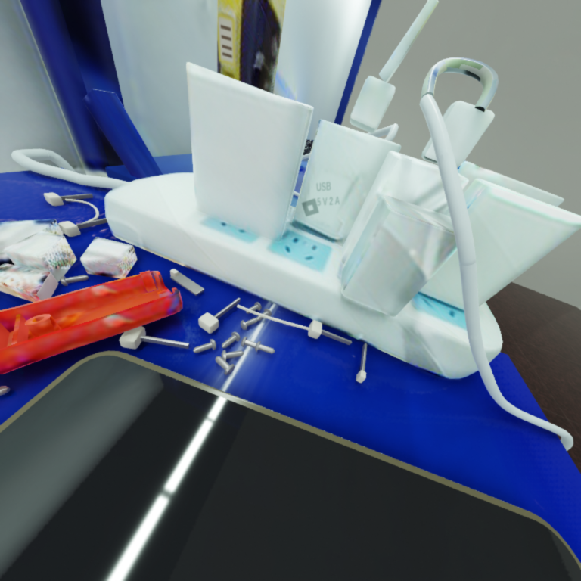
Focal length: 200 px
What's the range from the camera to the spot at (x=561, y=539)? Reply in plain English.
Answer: Roughly 2.4 inches from the viewpoint.
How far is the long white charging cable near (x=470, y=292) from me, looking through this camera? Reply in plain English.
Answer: 2.4 inches.
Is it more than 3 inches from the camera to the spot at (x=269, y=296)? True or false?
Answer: true
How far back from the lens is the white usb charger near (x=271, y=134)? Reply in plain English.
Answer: Looks like 3.4 inches.
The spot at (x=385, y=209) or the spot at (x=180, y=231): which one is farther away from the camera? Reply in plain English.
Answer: Farther: the spot at (x=180, y=231)
